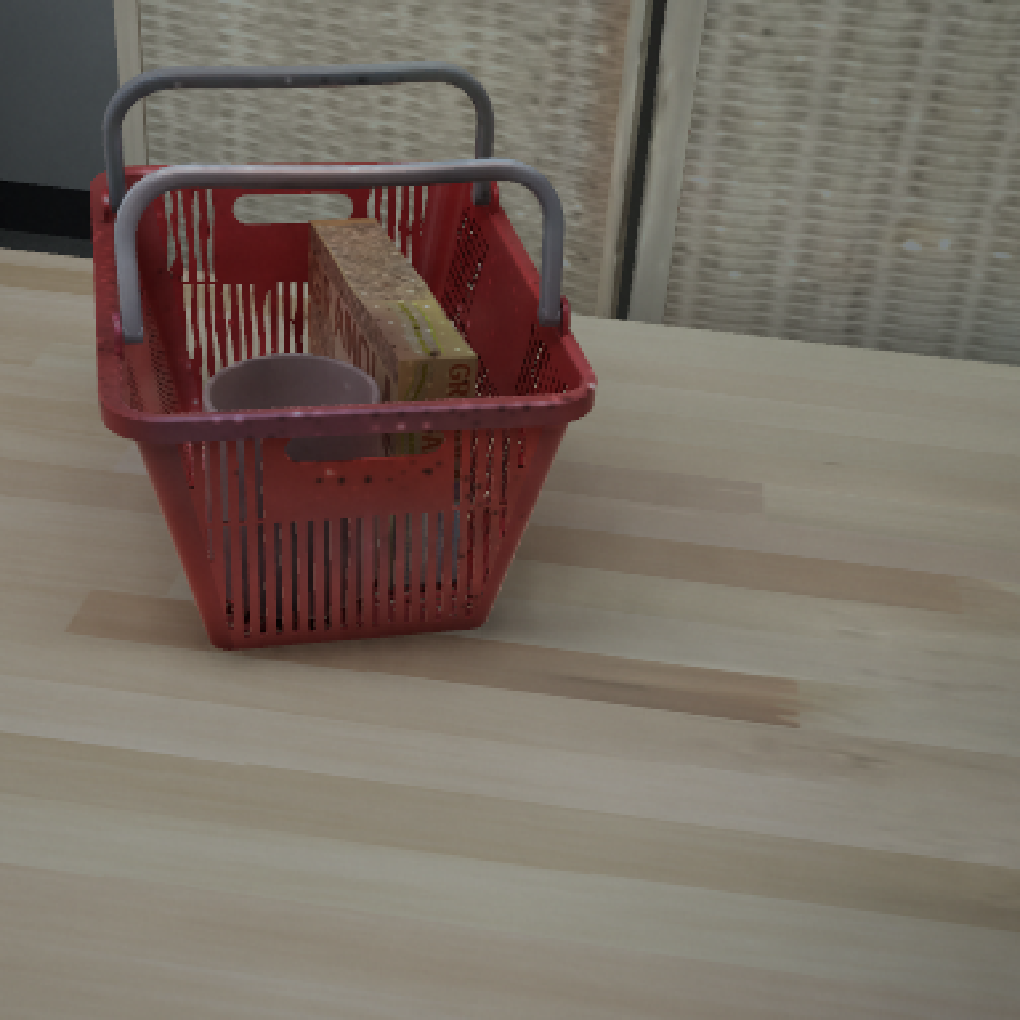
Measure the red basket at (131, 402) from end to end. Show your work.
Physical size ≈ 27.0 cm
Edges: (335, 64), (356, 639)
Apparent size = √((356 − 335)² + (639 − 64)²) = 575 px
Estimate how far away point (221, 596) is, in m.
0.64
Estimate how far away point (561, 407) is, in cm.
60.2
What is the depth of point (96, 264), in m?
0.68
